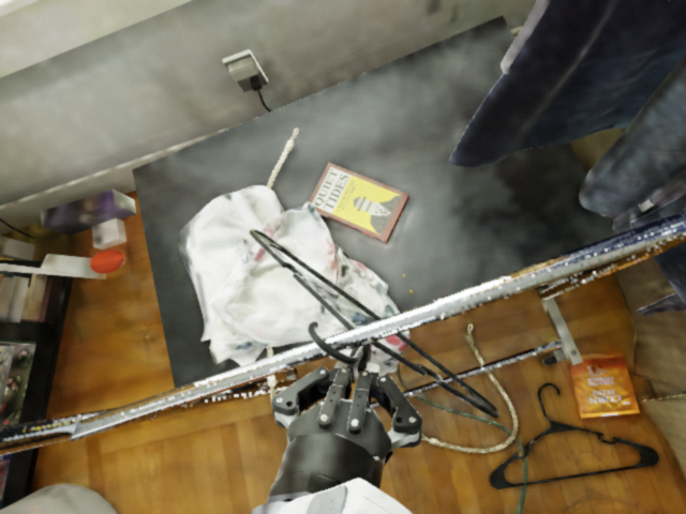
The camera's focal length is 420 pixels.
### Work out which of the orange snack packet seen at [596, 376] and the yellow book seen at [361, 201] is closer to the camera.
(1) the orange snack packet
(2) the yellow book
(2)

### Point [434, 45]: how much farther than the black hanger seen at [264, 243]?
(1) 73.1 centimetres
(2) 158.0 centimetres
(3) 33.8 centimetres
(3)

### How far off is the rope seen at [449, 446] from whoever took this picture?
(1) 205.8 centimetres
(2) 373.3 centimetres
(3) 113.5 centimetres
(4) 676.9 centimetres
(3)

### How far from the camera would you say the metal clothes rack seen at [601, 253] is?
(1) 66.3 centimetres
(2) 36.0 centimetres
(2)

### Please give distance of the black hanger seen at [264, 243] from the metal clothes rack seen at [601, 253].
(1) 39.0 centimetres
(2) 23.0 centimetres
(1)

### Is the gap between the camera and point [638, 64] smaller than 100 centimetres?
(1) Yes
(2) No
(1)

